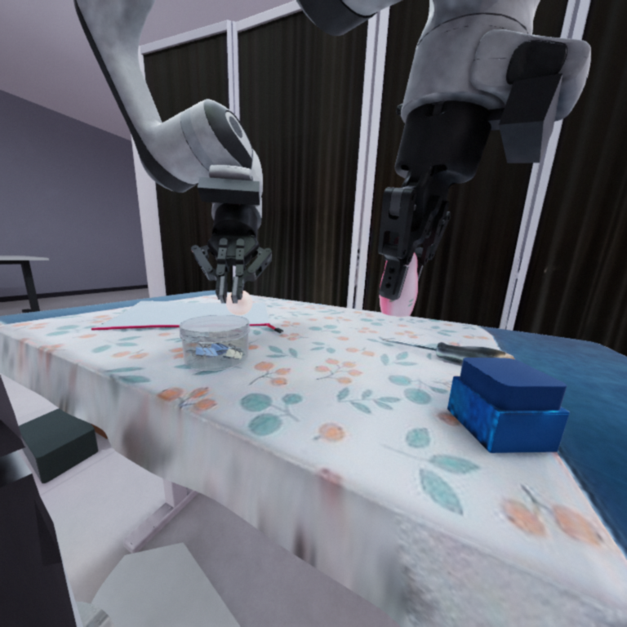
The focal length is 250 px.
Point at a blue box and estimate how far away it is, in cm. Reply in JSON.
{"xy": [484, 388], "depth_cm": 22.0}
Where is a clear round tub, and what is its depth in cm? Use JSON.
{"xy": [237, 354], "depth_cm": 34.6}
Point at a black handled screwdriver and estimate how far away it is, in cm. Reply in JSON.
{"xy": [482, 352], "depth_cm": 36.4}
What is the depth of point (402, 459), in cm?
20.0
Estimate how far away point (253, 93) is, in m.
0.984
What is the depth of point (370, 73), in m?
0.816
